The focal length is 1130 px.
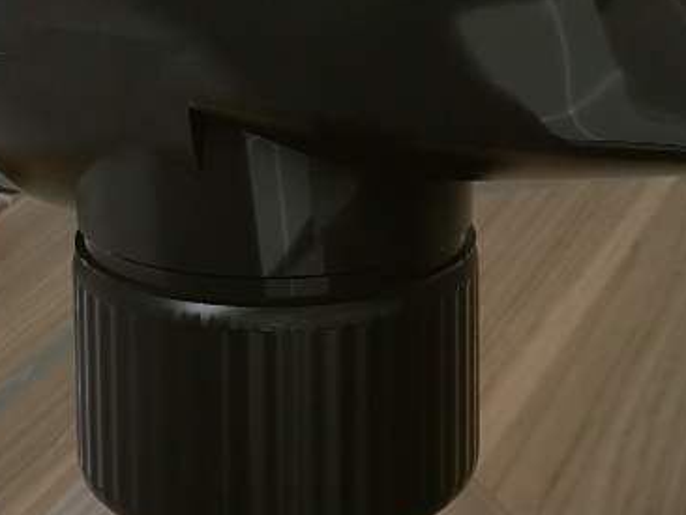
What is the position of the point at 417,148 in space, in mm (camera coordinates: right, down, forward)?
(4, -6, 63)

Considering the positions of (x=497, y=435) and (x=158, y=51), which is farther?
(x=497, y=435)

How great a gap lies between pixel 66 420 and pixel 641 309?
240 mm

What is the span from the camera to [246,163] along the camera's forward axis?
2.73 inches

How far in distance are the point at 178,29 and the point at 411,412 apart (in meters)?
0.030

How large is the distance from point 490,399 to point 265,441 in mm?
306

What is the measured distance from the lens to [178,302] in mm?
73

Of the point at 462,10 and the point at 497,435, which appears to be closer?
the point at 462,10

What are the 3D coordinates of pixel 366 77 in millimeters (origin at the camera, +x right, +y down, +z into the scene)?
(1, -10, 62)

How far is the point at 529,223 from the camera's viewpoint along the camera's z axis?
0.479 m

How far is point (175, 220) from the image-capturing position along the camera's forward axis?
0.235ft

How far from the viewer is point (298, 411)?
0.243 feet

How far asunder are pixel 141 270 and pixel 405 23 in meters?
0.025

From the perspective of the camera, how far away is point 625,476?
12.47 inches

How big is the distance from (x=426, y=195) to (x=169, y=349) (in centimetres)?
2.0

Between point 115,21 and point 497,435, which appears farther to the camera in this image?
point 497,435

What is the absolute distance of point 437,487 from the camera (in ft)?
0.267

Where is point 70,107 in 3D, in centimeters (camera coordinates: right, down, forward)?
(-1.8, -1.0, 7.3)

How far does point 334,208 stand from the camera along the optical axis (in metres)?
0.071

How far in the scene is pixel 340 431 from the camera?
75 mm

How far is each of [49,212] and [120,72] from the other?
0.723 metres
